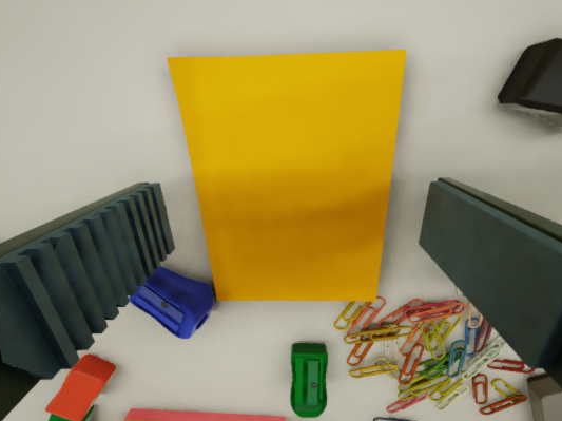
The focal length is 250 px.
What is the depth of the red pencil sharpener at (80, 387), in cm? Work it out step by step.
Actual size ≈ 2.0 cm
Edges: (65, 378), (96, 398)
Size in pixels = √((96 − 65)² + (398 − 378)²) = 37 px
Depth = focal length × actual size ÷ size in pixels = 250 × 2.0 ÷ 37 = 13.5 cm
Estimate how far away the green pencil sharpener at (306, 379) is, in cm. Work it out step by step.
Actual size ≈ 1.8 cm
Edges: (291, 379), (325, 380)
Size in pixels = √((325 − 291)² + (380 − 379)²) = 34 px
Depth = focal length × actual size ÷ size in pixels = 250 × 1.8 ÷ 34 = 13.2 cm
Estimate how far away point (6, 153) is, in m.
0.099
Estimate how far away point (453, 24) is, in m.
0.082
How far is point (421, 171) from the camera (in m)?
0.101
